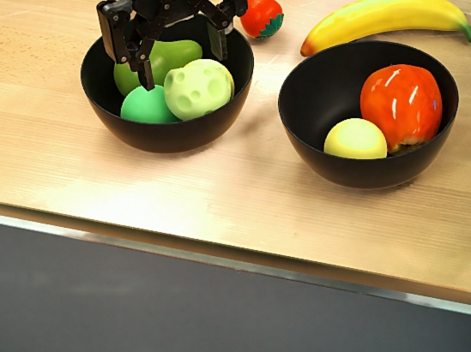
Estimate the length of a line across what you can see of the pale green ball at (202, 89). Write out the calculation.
Actual span ~ 6.5 cm
Edges: (164, 97), (230, 84)
Span in the image = sqrt((230 - 164)**2 + (97 - 84)**2) = 67 px
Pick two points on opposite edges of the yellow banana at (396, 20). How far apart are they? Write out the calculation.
Actual span ~ 15.5 cm
Edges: (312, 28), (463, 15)
Span in the image = sqrt((463 - 312)**2 + (28 - 15)**2) = 152 px
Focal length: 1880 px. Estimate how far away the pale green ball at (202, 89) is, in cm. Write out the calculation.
Depth = focal length * actual span / span in the image = 1880 * 6.5 / 67 = 182.4 cm
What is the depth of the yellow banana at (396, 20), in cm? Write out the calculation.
Depth = focal length * actual span / span in the image = 1880 * 15.5 / 152 = 191.7 cm
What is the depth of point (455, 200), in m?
1.77
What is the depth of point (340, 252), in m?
1.73
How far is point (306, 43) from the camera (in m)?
1.92
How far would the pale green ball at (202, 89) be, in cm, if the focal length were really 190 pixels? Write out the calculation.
Depth = focal length * actual span / span in the image = 190 * 6.5 / 67 = 18.4 cm
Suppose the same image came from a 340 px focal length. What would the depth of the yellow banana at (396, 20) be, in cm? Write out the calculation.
Depth = focal length * actual span / span in the image = 340 * 15.5 / 152 = 34.7 cm
